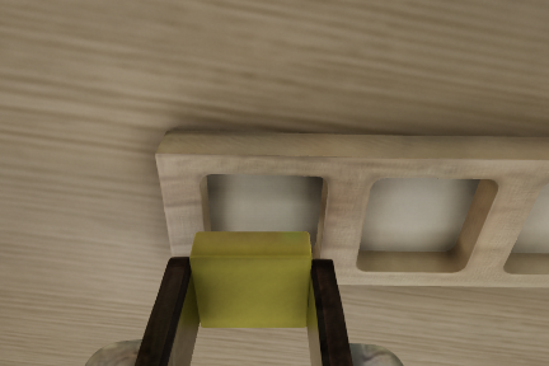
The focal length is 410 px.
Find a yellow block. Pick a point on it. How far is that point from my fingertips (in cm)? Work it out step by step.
Where the fingertips would meet: at (253, 277), depth ≈ 11.9 cm
Yellow block: at (247, 270), depth ≈ 10.6 cm
Forward = object depth − fingertip depth = 10.6 − 11.9 = -1.3 cm
Right of the fingertips ≈ -0.1 cm
Down from the fingertips ≈ -0.5 cm
Total distance = √(forward² + right² + down²) = √((-1.3)² + (-0.1)² + (-0.5)²) = 1.4 cm
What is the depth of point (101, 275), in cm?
16.5
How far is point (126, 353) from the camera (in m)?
0.090
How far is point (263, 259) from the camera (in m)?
0.104
